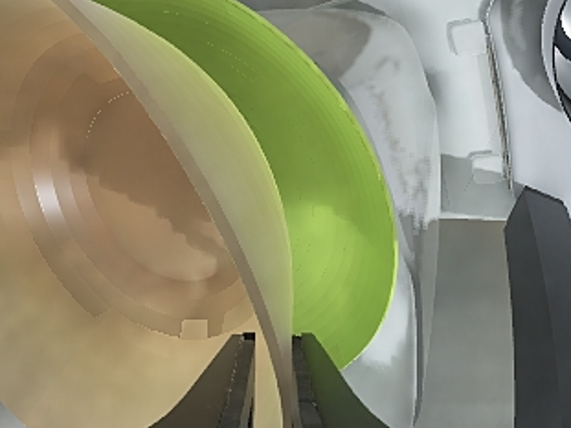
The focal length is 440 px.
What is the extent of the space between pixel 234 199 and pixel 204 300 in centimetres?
11.4

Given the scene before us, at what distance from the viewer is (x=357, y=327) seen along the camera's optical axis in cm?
15.8

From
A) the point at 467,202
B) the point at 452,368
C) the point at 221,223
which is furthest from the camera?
the point at 452,368

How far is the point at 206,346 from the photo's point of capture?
0.16 metres

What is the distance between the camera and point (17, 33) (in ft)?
0.36

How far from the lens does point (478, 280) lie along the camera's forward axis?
703 mm

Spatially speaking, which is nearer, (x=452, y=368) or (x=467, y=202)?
(x=467, y=202)

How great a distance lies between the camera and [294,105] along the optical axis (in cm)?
13.6

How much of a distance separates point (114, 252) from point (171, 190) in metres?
0.05

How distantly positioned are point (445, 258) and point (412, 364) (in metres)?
0.62

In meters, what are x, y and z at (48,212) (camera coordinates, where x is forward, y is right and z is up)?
(0.175, -0.105, 0.001)

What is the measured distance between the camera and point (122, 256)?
7.23 inches

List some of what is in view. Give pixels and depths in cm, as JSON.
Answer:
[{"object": "beige bowl", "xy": [123, 166], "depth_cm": 16.3}]

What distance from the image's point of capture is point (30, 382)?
15.6cm

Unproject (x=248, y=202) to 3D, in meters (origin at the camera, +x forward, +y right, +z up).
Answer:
(0.071, -0.006, 0.002)

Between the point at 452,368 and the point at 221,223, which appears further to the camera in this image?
the point at 452,368

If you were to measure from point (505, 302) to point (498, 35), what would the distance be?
43.8 centimetres

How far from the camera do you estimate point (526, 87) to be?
38.2 cm
